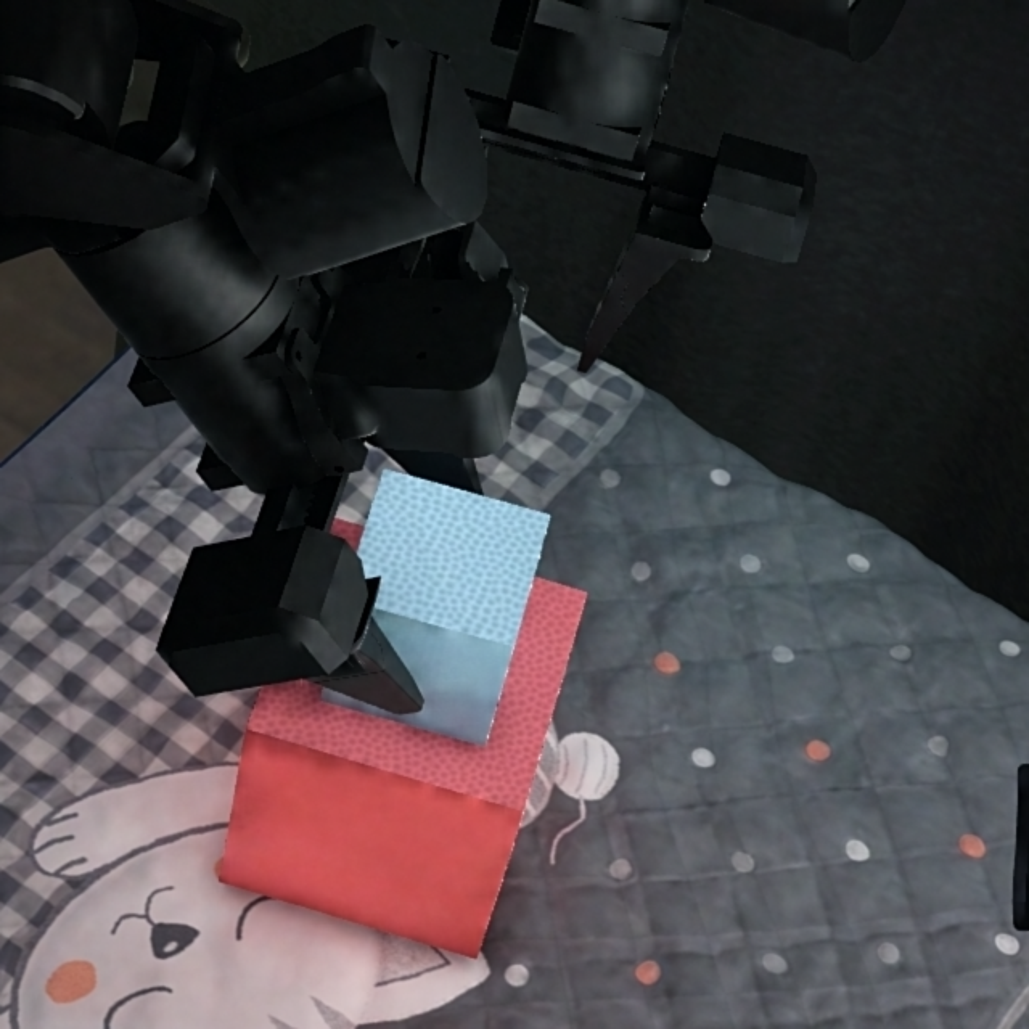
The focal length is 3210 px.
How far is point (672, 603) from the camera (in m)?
1.29
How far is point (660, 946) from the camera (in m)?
1.19
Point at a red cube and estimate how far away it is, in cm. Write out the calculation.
Pixel: (385, 857)
Endpoints: (259, 694), (533, 776)
Apparent size = √((533 - 259)² + (776 - 694)²) = 286 px
Physical size ≈ 9.9 cm
Distance = focal length × physical size / apparent size = 3210 × 9.9 / 286 = 111.1 cm
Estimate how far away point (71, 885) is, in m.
1.16
